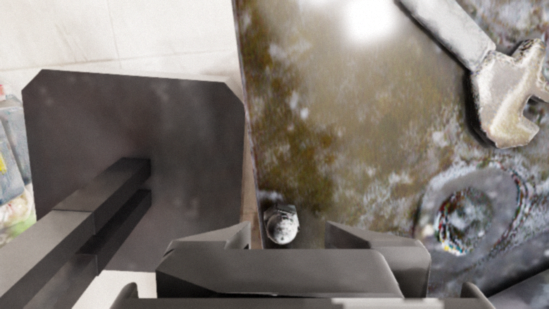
Operator: whats the distance to point (482, 3) from the gripper fingers
(in cm) Return JSON.
Robot: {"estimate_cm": 15.3}
Operator: In the wrist cam, what up/down offset separates the end effector's pointing axis from the wrench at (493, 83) in cm? Return JSON. Use signs: + is up.
Robot: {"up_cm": 7.9}
Operator: Operator question: how far should I jog the arm left/right and up/down to center on point (519, 54) in cm? Return JSON. Use signs: + is right and up.
Robot: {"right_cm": 11.5, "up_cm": 9.3}
Operator: Is the gripper's aim off point (288, 15) by no more than 5 cm? Return JSON.
Robot: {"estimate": false}
Operator: Can you see if the wrench is left of the fingertips? Return JSON.
Robot: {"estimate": false}
